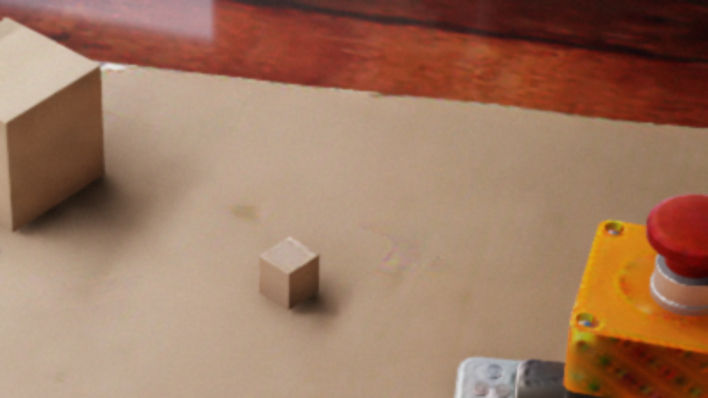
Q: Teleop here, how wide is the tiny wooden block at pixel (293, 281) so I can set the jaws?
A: Approximately 2.5 cm.
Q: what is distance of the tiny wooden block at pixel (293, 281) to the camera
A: Approximately 117.2 cm.
